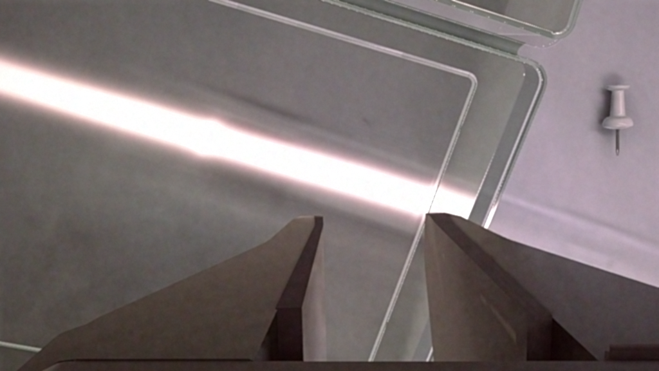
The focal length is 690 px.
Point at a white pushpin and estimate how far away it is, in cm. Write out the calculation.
Position in the image: (612, 121)
Edge pixels: (617, 85), (617, 155)
Apparent size = 155 − 85 = 70 px
Physical size ≈ 2.2 cm
Distance = focal length × physical size / apparent size = 690 × 2.2 / 70 = 21.7 cm
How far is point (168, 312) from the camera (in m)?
0.077
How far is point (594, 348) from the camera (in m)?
0.065
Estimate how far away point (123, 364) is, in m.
0.059
